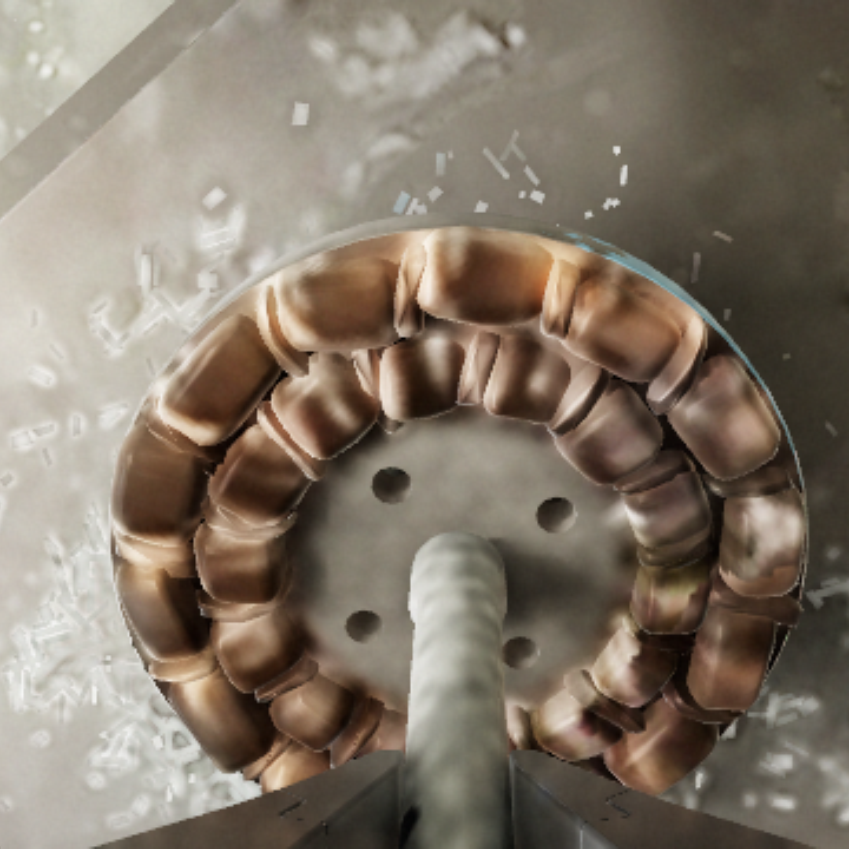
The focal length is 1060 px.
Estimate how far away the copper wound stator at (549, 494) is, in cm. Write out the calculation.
Physical size ≈ 13.2 cm
Endpoints: (132, 645), (780, 411)
Size in pixels = sqrt((780 - 132)^2 + (645 - 411)^2) = 689 px
Distance = focal length * physical size / size in pixels = 1060 * 13.2 / 689 = 20.3 cm
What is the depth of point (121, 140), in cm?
24.9
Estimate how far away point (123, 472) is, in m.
0.19
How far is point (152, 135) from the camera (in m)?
0.25
